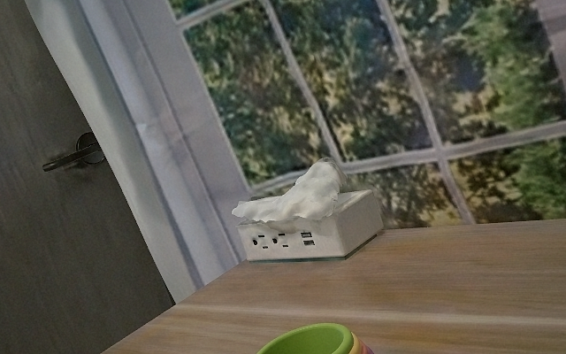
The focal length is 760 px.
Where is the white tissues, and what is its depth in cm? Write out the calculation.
Pixel: (320, 185)
Edges: (261, 220), (346, 176)
Span in pixels = √((346 − 261)² + (220 − 176)²) = 96 px
Actual span ≈ 9.7 cm
Distance from the camera = focal length × actual span ÷ span in pixels = 760 × 9.7 ÷ 96 = 76.8 cm
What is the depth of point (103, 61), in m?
0.92
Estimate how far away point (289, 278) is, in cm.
72.6
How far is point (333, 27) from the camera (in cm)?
71.2
